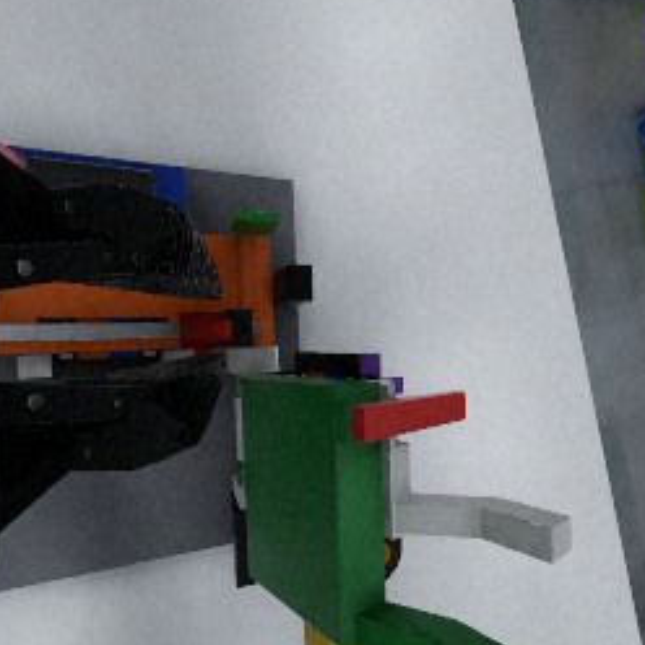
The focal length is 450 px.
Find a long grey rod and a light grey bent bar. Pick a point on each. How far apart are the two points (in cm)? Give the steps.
Long grey rod: pixel (110, 329), depth: about 19.7 cm
Light grey bent bar: pixel (435, 516), depth: about 16.9 cm
Offset across the image: about 15.8 cm
Depth offset = 19.7 - 16.9 = 2.8 cm
Straight-line distance = sqrt(offset across the image^2 + depth offset^2) = sqrt(15.8^2 + 2.8^2) = 16.0 cm
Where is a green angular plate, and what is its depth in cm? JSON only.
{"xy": [313, 565], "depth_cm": 17.2}
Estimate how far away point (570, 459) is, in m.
0.41
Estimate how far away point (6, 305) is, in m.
0.20
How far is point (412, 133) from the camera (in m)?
0.33
